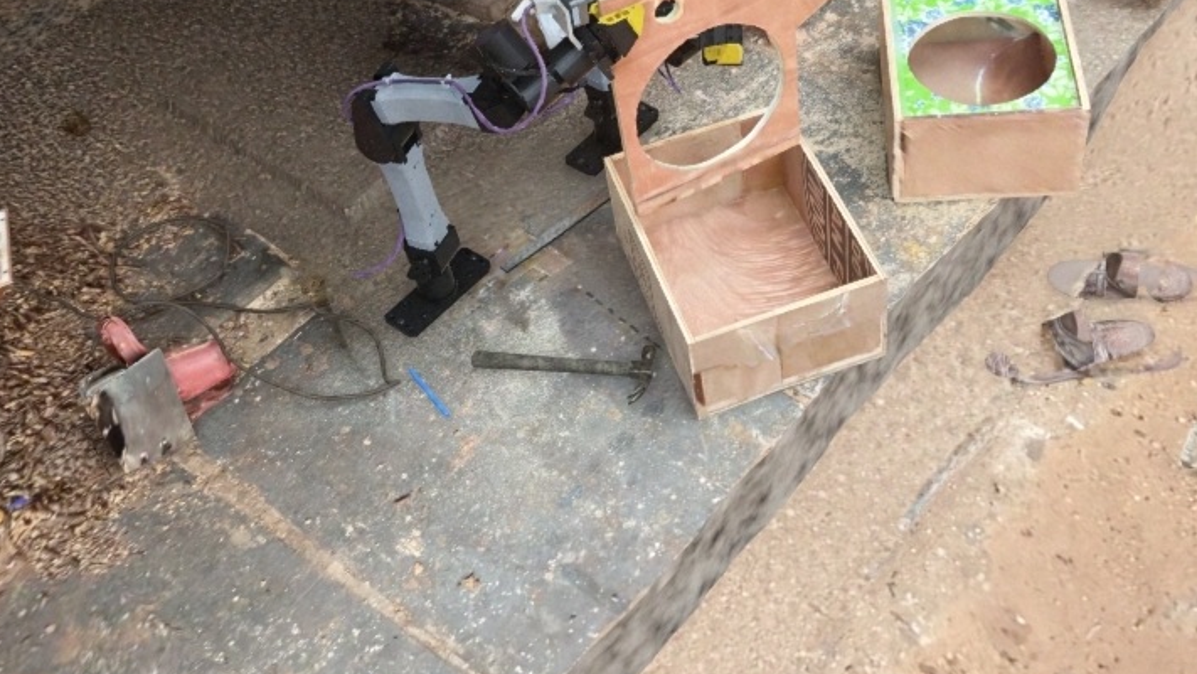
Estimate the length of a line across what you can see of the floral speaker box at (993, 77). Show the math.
Real size ≈ 33.8 cm
Edges: (882, 85), (1082, 71)
Apparent size = √((1082 - 882)² + (85 - 71)²) = 200 px
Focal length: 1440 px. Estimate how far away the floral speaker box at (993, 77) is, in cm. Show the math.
Distance = focal length × real size / apparent size = 1440 × 33.8 / 200 = 243.4 cm
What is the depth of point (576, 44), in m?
1.911
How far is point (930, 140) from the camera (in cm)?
239.8
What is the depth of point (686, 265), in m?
2.458
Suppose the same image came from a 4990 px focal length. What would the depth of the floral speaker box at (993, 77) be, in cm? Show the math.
Distance = focal length × real size / apparent size = 4990 × 33.8 / 200 = 843.3 cm
